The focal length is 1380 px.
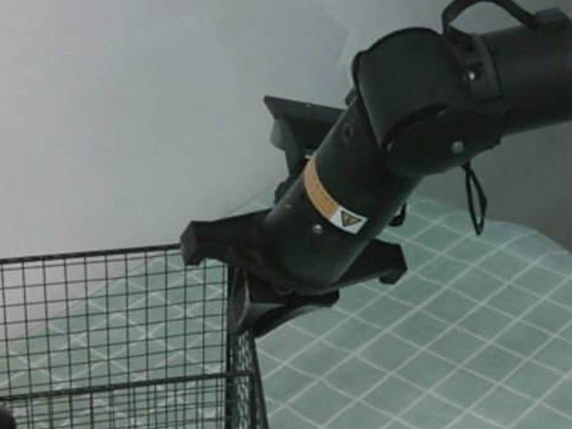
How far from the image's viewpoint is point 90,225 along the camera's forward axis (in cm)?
125.4

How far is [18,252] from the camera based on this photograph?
1.190 m

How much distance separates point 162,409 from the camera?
113.4 cm

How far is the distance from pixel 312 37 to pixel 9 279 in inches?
17.08

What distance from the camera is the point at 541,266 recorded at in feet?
4.372

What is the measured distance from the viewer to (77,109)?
3.901ft

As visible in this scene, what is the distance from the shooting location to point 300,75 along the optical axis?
4.742 ft

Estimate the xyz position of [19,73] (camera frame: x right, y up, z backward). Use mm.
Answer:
(-214, 114, -1121)

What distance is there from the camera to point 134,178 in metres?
1.282

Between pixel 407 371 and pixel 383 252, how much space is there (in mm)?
350

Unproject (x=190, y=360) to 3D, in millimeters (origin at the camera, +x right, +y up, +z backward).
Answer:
(-82, -125, -1194)

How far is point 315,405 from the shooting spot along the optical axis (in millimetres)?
1139

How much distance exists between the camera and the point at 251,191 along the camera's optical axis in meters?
1.443

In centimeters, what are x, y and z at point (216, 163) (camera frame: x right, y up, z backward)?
(-6.9, 5.1, -137.7)

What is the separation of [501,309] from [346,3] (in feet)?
1.307

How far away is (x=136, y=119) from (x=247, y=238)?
0.470 meters
